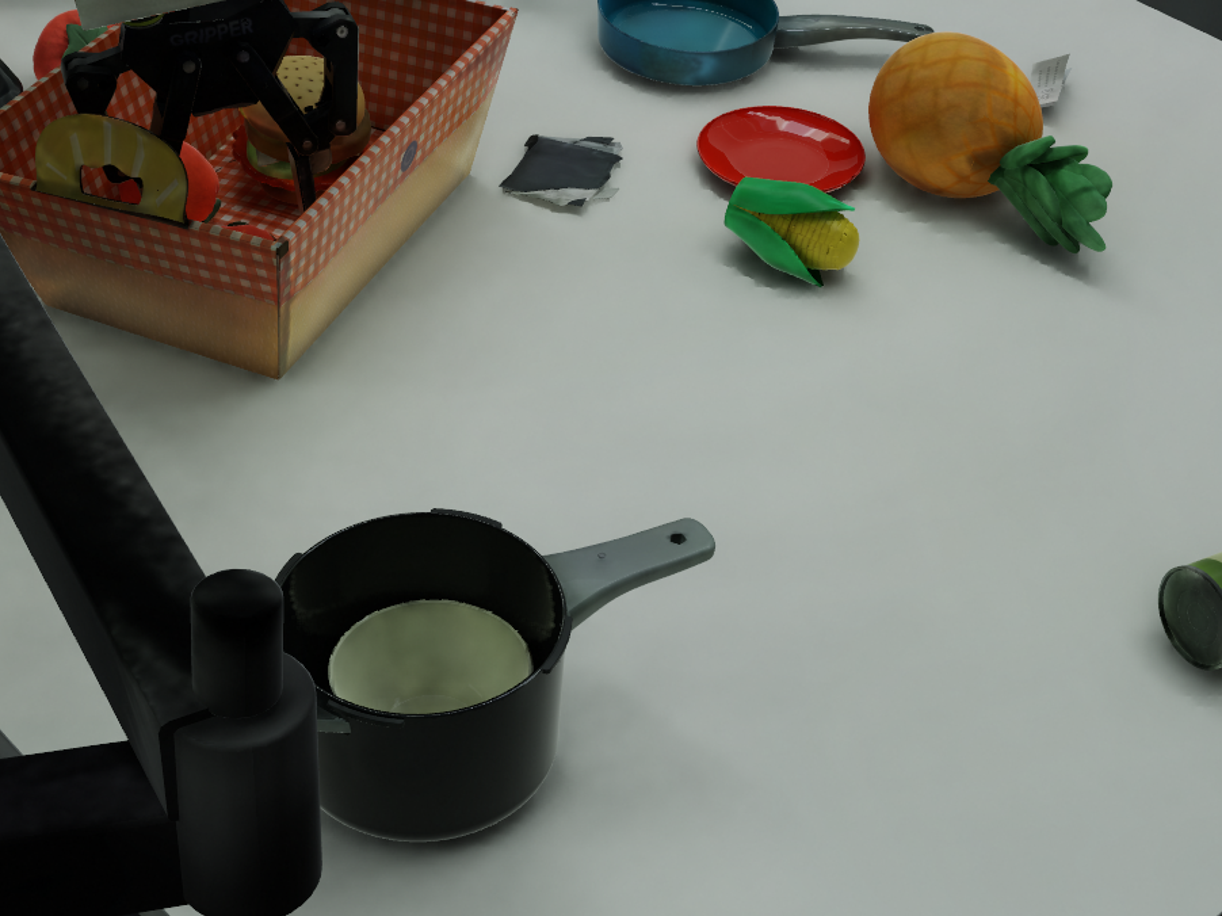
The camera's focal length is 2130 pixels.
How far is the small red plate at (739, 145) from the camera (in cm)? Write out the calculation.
True span ≈ 9.8 cm
Edges: (696, 142), (865, 152)
Span in the image = √((865 - 696)² + (152 - 142)²) = 169 px
Depth = focal length × true span / span in the image = 2130 × 9.8 / 169 = 123.5 cm
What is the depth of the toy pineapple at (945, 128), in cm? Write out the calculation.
True span ≈ 12.6 cm
Edges: (868, 113), (1086, 156)
Span in the image = √((1086 - 868)² + (156 - 113)²) = 222 px
Depth = focal length × true span / span in the image = 2130 × 12.6 / 222 = 120.9 cm
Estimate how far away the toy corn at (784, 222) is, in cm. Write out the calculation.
True span ≈ 7.4 cm
Edges: (731, 196), (854, 257)
Span in the image = √((854 - 731)² + (257 - 196)²) = 137 px
Depth = focal length × true span / span in the image = 2130 × 7.4 / 137 = 115.1 cm
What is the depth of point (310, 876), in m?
0.405
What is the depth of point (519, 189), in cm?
119.5
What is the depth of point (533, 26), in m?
1.347
